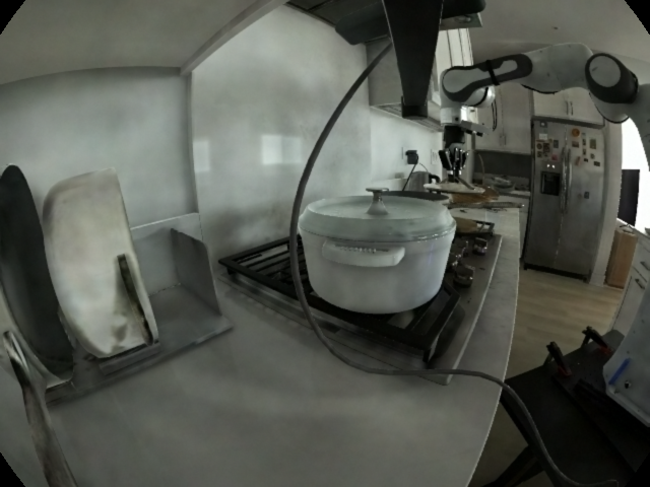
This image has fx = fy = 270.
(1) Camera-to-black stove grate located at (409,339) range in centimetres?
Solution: 28.9 centimeters
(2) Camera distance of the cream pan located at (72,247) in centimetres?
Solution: 18.3 centimeters
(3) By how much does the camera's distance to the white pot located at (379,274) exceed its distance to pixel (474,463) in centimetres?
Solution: 15.2 centimeters
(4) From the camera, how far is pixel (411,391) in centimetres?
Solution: 26.3 centimeters
